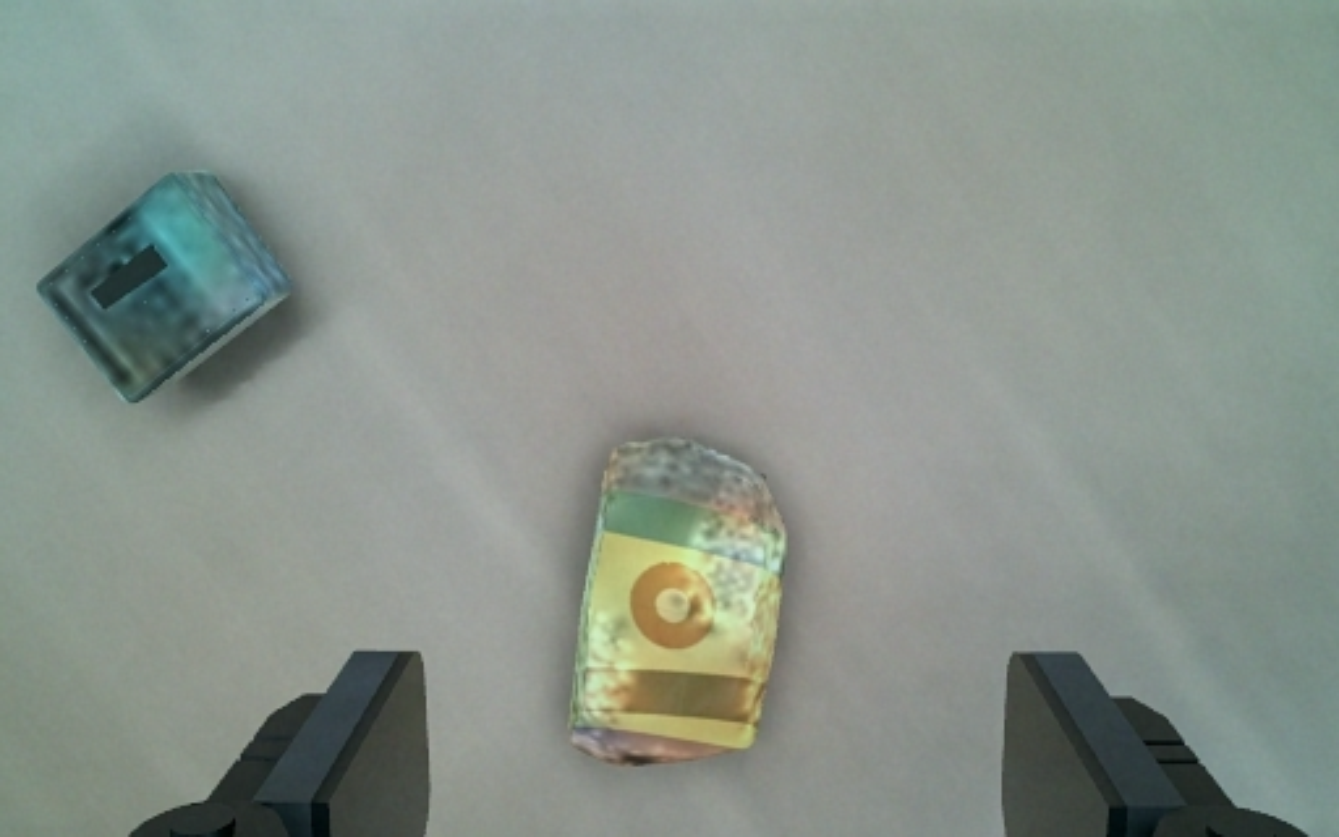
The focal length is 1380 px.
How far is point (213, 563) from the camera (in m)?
0.269
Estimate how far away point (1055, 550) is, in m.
0.263
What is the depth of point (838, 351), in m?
0.256
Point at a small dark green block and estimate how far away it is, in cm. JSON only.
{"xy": [139, 286], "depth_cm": 23.7}
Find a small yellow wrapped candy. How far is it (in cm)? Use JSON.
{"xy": [673, 668], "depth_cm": 25.7}
